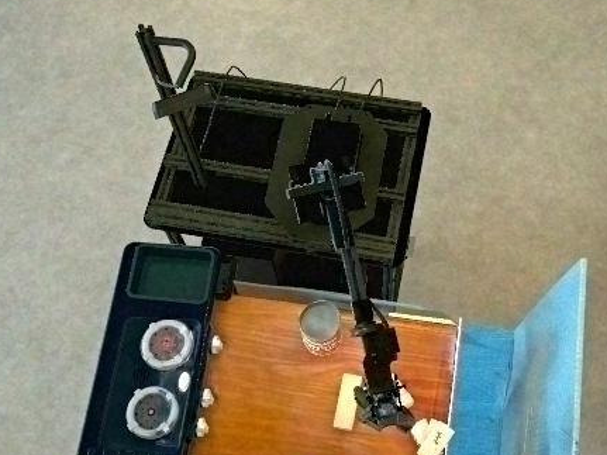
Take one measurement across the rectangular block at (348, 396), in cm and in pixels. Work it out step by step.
Actual span ≈ 9.1 cm
Edge pixels: (342, 429), (353, 374)
Span in the image = √((353 - 342)² + (429 - 374)²) = 56 px
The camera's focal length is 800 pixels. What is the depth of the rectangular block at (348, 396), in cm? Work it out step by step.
Depth = focal length · actual span / span in the image = 800 · 9.1 / 56 = 130.0 cm
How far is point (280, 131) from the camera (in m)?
1.506
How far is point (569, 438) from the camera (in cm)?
118.8
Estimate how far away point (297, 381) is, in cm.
133.8
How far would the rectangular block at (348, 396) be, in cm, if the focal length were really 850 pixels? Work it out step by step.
Depth = focal length · actual span / span in the image = 850 · 9.1 / 56 = 138.1 cm
